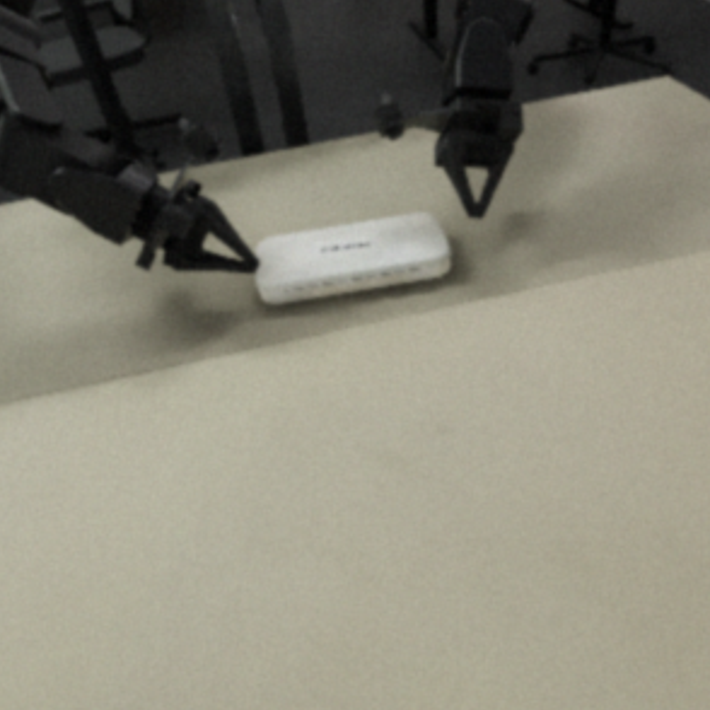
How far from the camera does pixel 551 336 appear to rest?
1.746 feet

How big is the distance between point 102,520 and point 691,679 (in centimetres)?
39.2

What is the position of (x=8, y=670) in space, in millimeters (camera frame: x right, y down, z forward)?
(-217, 194, 394)

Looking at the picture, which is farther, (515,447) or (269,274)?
(269,274)

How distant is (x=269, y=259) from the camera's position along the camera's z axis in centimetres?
61.0

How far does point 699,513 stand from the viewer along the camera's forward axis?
16.25 inches

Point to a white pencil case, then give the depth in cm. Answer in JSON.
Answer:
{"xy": [385, 252], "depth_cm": 59.7}

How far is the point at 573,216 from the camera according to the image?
0.650 meters

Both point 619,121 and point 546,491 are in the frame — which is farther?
point 619,121

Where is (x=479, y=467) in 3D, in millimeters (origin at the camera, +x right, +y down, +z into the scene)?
(92, 81, 453)

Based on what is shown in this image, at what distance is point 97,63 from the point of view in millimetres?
1346

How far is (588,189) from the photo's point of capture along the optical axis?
2.239 ft

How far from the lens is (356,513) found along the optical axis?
0.439 metres

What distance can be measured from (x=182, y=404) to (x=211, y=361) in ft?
0.172

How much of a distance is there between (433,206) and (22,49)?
48.9cm

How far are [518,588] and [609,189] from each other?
19.12 inches

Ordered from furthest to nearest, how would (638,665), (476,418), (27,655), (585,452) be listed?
(476,418)
(585,452)
(27,655)
(638,665)

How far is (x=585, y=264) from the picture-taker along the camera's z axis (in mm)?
593
